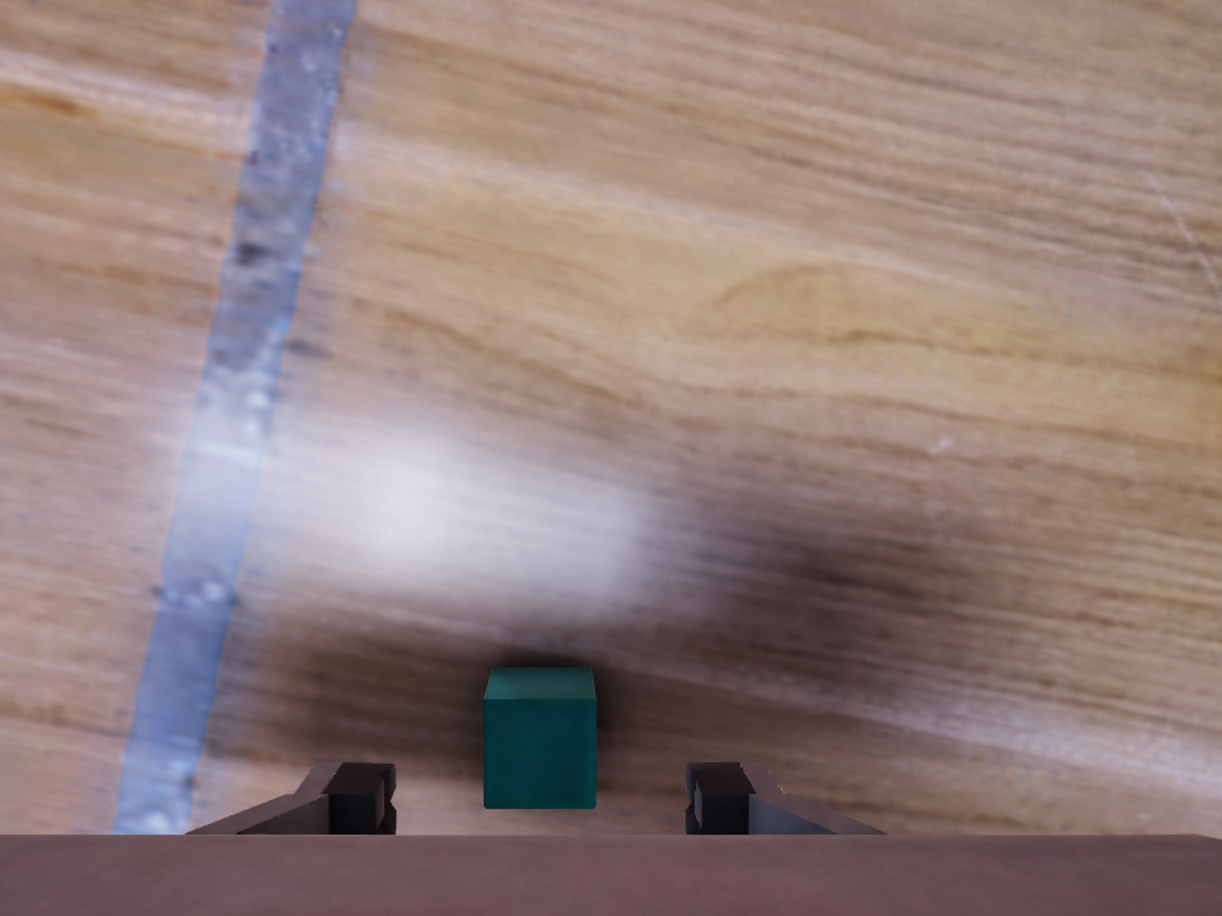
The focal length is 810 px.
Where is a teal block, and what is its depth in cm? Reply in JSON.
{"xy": [528, 737], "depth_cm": 17.9}
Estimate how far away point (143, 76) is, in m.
0.195
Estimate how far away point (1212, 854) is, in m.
0.102
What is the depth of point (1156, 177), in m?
0.196
